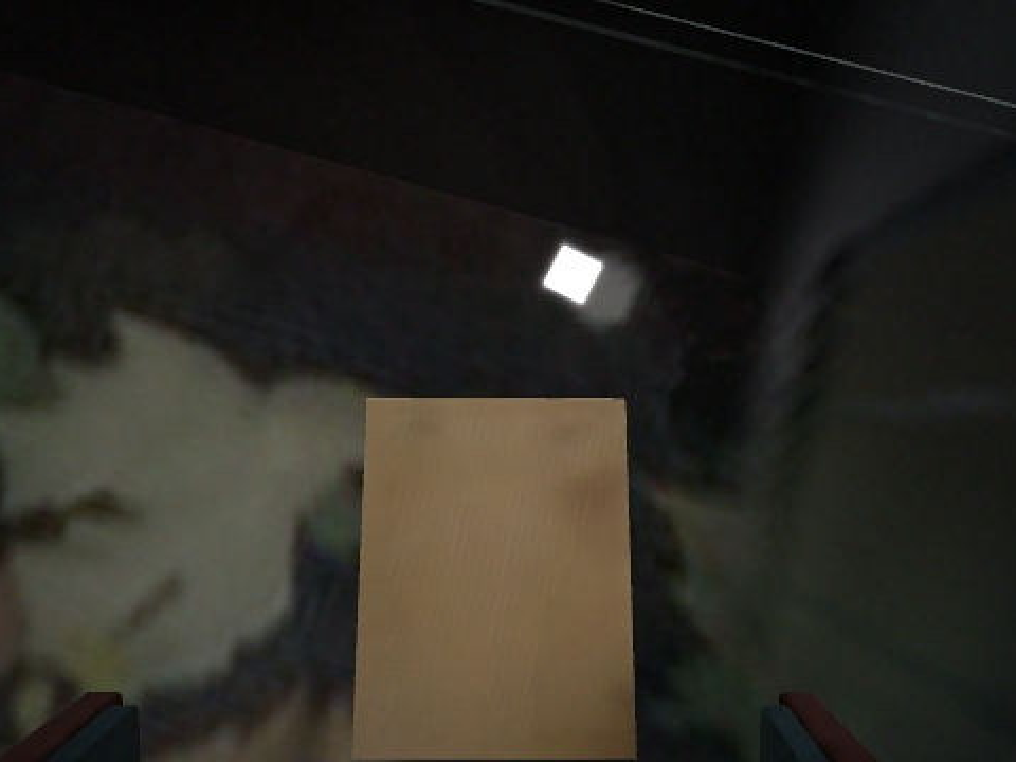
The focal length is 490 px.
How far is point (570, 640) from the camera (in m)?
0.108
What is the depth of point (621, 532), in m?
0.110
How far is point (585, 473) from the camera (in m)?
0.112
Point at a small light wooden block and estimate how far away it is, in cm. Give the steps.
Location: (481, 581)
Edge pixels: (359, 578), (630, 578)
Size in pixels = 630 - 359 = 271 px
Actual size ≈ 6.1 cm
Distance = focal length × actual size / size in pixels = 490 × 6.1 / 271 = 11.0 cm
